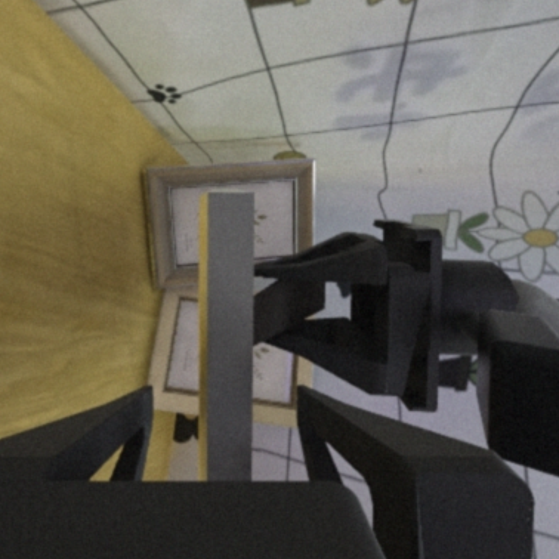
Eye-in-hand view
[INFO] sensor-to-spot at [141, 221] distance: 0.361 meters.
[INFO] depth diff the spot at [261, 363] - the spot at [110, 89]: 0.178 meters.
[INFO] the spot at [333, 268] z-depth: 0.207 meters.
